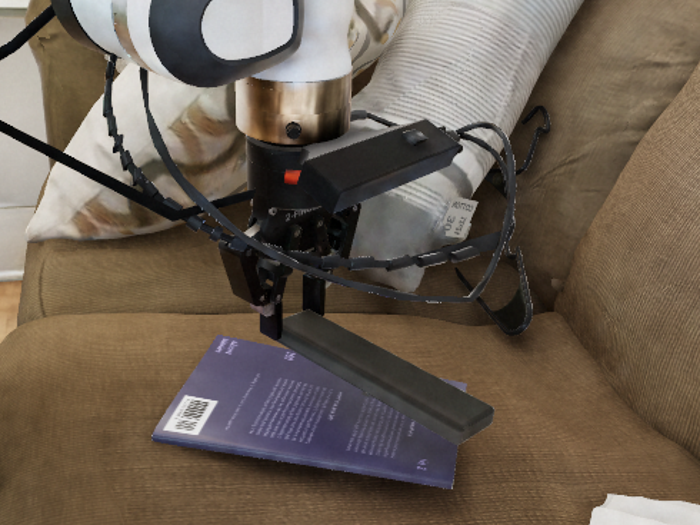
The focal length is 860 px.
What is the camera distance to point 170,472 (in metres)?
0.637

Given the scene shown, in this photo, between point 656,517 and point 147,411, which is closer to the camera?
point 656,517

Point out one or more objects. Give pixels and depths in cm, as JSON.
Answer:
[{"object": "black bent wire", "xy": [509, 319], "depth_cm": 96.6}, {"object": "dark remote", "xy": [403, 391], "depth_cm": 65.4}]

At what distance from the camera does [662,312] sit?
2.548ft

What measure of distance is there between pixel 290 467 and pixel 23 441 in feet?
0.687

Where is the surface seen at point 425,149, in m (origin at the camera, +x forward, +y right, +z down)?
(0.646, 0.056, -0.085)

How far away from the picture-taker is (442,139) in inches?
26.16

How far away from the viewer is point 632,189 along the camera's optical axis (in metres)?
0.875

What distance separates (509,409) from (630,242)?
8.09 inches

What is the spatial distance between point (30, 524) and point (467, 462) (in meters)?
0.333

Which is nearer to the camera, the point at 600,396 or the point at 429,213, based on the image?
the point at 600,396

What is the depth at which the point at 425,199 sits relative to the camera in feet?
3.070

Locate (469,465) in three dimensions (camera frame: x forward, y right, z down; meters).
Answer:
(0.695, 0.096, 0.164)

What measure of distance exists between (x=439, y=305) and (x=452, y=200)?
148 millimetres

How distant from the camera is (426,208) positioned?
0.934 meters

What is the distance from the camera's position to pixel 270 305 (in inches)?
27.84

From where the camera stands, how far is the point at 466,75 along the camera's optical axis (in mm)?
999

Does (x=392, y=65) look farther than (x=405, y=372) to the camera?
Yes
